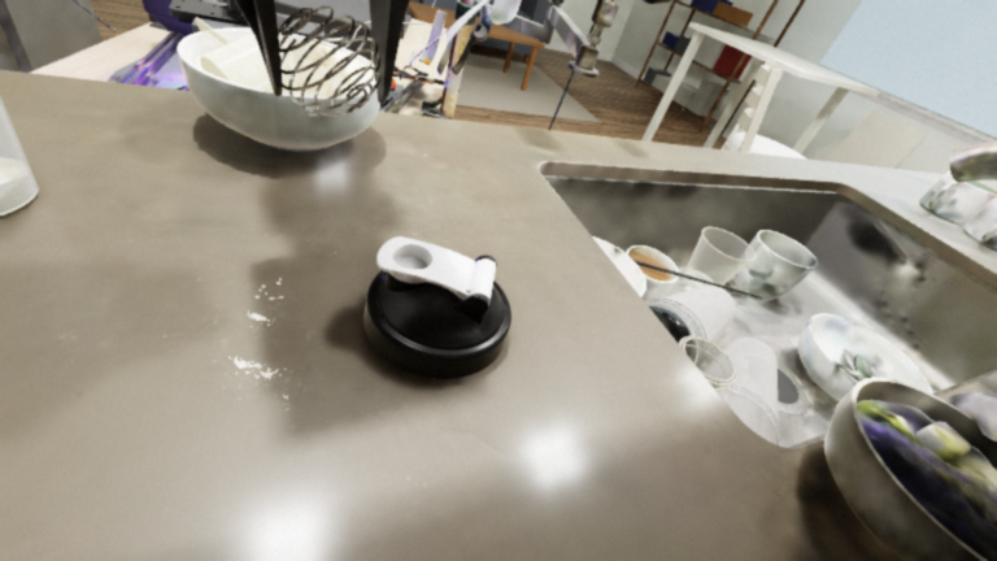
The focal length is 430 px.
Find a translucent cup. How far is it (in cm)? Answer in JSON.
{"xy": [715, 256], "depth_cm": 70.0}
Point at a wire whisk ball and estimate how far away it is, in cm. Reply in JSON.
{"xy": [290, 18], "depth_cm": 20.2}
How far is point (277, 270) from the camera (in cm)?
28.7
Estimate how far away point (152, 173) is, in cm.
32.7
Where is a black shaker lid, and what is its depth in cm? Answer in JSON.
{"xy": [439, 314], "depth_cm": 25.1}
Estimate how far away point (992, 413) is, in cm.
27.1
